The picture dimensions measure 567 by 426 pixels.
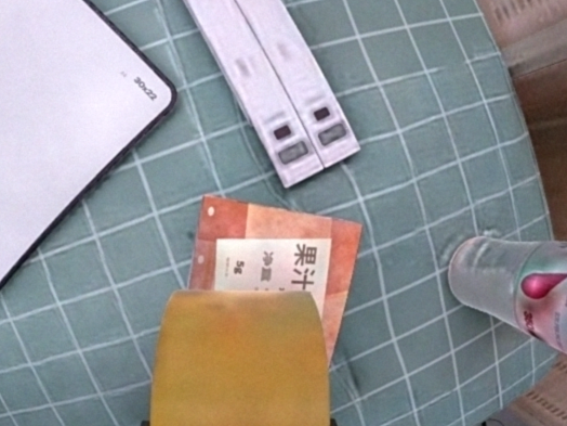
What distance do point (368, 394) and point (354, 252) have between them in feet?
0.47

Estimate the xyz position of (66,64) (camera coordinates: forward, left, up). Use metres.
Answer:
(0.228, 0.151, 0.106)

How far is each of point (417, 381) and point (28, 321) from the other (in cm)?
32.1

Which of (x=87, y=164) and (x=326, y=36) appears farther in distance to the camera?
(x=326, y=36)

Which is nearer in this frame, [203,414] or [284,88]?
[203,414]

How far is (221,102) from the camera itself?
257mm

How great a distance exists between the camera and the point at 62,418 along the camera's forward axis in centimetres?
24.7

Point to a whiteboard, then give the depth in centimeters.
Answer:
(39, 76), 22.4 centimeters

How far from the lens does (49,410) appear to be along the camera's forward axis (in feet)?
0.80

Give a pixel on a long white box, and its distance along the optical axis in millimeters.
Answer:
(219, 1), 235 millimeters

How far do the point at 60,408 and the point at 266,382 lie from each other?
0.808 feet

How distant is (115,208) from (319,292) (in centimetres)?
14.8

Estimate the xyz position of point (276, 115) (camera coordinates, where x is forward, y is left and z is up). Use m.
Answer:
(0.247, 0.004, 0.064)

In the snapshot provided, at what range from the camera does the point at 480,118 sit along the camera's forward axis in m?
0.30

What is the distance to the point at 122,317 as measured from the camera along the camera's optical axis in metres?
0.25

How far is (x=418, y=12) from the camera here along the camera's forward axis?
0.924 ft

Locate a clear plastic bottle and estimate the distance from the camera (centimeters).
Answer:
(559, 292), 17.2 centimeters

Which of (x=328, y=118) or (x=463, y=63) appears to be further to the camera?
(x=463, y=63)

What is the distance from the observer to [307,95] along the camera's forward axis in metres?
0.25

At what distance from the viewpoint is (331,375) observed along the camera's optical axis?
28.5cm
